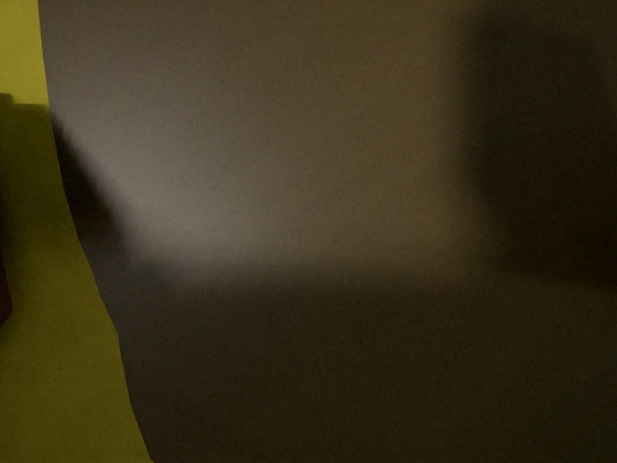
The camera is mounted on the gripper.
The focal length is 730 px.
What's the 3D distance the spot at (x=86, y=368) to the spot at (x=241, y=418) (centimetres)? Just about 1.8 centimeters.
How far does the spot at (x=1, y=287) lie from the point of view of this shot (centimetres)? The spot at (x=1, y=287) sits about 7.6 centimeters away.
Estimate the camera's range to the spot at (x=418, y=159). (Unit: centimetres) Looks like 8.0 centimeters.
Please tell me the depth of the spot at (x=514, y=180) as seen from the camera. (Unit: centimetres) About 8.0 centimeters.
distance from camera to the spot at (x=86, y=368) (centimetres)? Roughly 8.1 centimeters.
